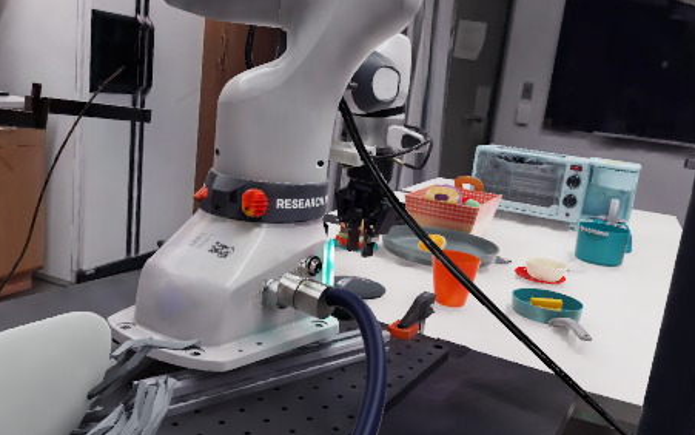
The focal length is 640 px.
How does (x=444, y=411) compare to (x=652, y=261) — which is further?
(x=652, y=261)

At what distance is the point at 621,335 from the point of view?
0.992m

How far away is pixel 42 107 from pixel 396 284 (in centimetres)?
63.0

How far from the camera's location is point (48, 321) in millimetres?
406

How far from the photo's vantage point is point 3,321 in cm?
68.4

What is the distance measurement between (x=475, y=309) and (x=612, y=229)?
64.4cm

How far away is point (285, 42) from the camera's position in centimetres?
93.8

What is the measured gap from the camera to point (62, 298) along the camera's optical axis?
76.9cm

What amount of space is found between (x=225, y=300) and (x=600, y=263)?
112.6cm

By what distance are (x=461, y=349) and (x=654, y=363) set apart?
0.376 metres

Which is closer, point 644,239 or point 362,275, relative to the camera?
point 362,275

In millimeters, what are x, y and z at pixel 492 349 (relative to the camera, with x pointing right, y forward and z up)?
(200, 875, -182)

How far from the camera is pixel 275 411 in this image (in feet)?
1.755

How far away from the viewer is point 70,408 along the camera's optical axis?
1.387 ft

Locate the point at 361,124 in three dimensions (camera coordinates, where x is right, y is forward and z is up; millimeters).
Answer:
(22, 983, 144)

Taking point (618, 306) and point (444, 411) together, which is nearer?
point (444, 411)

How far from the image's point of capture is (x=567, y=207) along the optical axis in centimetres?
178.9

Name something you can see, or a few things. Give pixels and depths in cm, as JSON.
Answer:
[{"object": "teal pot", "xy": [609, 250], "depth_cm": 142.0}, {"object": "cream bowl", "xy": [532, 264], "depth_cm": 122.6}, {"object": "red checkered basket", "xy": [452, 210], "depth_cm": 145.7}, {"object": "teal frying pan", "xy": [572, 321], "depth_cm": 94.4}]
